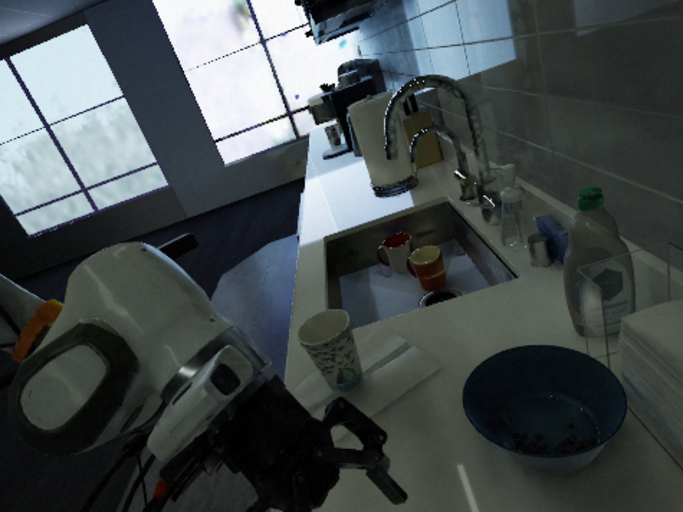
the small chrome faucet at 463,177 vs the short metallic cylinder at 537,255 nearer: the short metallic cylinder
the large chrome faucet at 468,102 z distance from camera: 38.4 inches
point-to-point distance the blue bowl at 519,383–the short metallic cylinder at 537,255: 13.4 inches
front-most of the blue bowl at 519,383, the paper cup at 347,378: the blue bowl
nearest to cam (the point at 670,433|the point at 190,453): the point at 190,453
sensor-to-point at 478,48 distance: 40.3 inches
